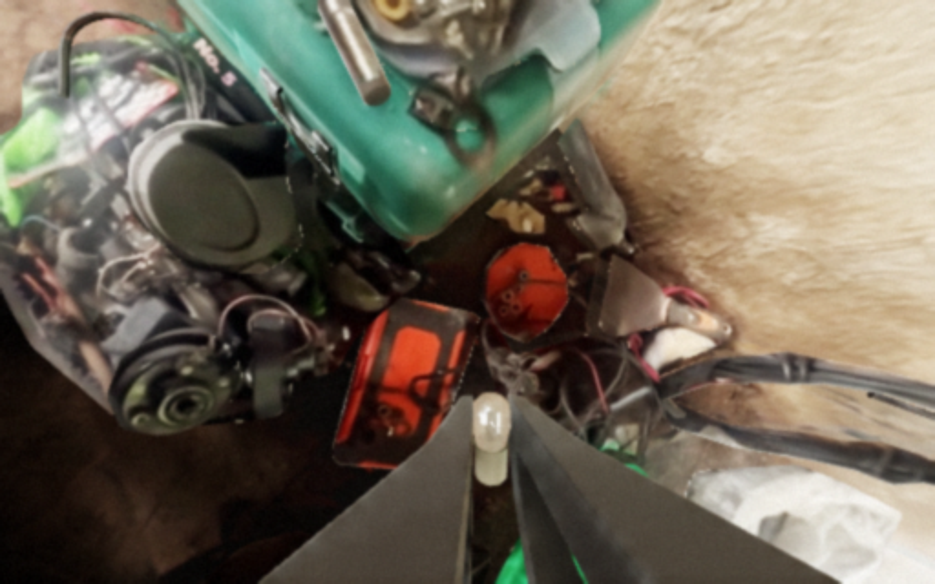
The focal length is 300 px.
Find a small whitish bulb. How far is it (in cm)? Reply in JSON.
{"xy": [486, 468], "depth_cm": 8.2}
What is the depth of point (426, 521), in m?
0.03
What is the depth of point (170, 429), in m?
0.19
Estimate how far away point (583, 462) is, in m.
0.04
